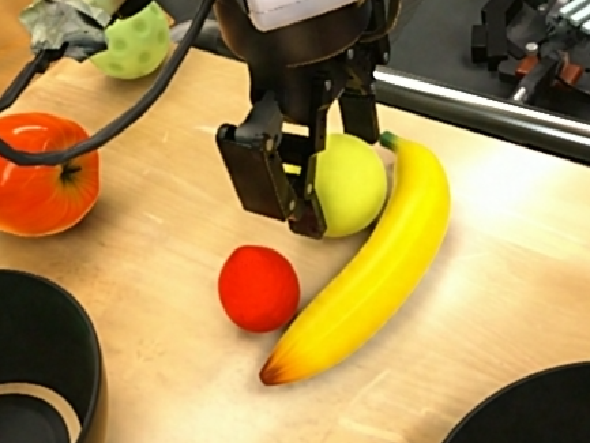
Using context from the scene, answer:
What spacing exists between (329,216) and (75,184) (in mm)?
167

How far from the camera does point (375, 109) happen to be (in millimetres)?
509

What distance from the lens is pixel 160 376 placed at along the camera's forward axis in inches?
18.96

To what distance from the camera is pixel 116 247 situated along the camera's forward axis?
21.79 inches

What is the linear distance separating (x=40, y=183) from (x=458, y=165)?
0.254 metres

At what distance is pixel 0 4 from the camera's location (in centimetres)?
106.3

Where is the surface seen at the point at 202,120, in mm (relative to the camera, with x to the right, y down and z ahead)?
(-66, -72, 620)

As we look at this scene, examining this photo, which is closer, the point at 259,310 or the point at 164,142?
the point at 259,310

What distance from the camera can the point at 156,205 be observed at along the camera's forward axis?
1.876ft

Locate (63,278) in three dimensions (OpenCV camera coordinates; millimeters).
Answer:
(-141, 34, 544)

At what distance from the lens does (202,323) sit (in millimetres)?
500

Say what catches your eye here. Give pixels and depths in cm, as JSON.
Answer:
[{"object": "red sphere", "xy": [254, 270], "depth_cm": 45.7}, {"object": "yellow banana", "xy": [398, 237], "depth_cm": 46.7}]

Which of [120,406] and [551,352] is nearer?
[551,352]

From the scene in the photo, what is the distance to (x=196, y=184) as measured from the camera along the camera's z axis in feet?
1.894

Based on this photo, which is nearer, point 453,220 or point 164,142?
point 453,220

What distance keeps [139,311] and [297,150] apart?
14.6 cm

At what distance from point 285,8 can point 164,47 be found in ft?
1.139

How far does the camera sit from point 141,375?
1.591ft
